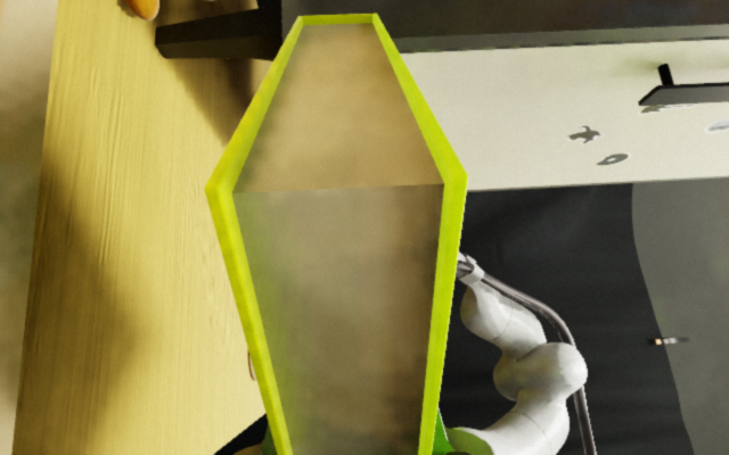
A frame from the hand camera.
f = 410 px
What's the distance between the point at x=318, y=21 and the point at x=44, y=93, in mm? Just the number. Answer: 132
How far are the point at x=461, y=397 and the point at x=709, y=71 from each other, in mm? Just the number. Answer: 1257
Tell me which of the point at x=461, y=397 and the point at x=44, y=93 is more distant from the lens. Answer: point at x=461, y=397
What depth would a depth sensor at the camera report for the point at x=709, y=71, in mm? Just the number. Answer: 418
The point at x=518, y=183 or the point at x=318, y=21: which one is farther away from the camera? Answer: point at x=518, y=183
From the camera, how far is the point at x=107, y=190, in mm? Just the number. Answer: 277
